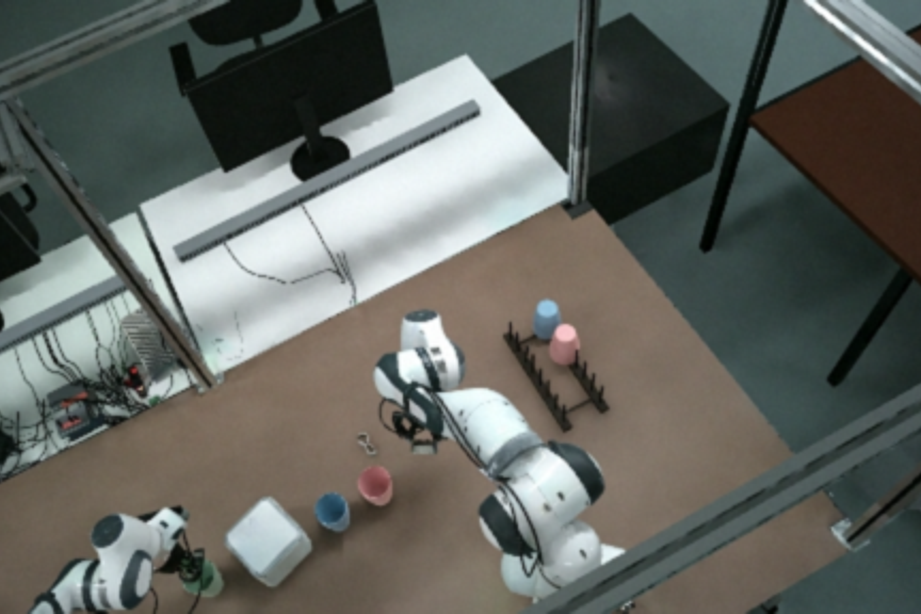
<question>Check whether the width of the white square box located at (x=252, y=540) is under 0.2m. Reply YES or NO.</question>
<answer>YES.</answer>
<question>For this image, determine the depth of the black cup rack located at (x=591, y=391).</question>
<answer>Roughly 2.21m.</answer>
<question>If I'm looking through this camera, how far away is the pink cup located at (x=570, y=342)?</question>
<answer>Roughly 2.18m.</answer>
